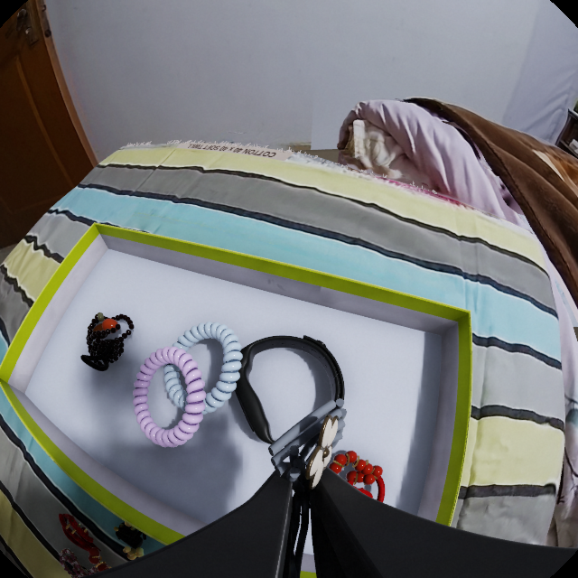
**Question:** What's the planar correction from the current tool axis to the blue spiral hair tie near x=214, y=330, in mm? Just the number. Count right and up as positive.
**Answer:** [-44, 37]

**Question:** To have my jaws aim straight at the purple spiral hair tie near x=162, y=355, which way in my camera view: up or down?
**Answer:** up

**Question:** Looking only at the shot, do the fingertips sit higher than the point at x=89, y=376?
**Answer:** no

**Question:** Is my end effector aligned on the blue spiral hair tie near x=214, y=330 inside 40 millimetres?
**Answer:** no

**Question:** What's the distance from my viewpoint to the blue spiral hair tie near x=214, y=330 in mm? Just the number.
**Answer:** 139

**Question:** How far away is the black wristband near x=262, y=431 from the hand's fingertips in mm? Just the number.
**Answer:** 48

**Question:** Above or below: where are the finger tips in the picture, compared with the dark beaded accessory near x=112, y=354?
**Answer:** below

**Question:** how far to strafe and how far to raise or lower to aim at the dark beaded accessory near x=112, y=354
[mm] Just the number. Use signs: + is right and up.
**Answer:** [-114, 19]

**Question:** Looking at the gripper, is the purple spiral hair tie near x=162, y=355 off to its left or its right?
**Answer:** left

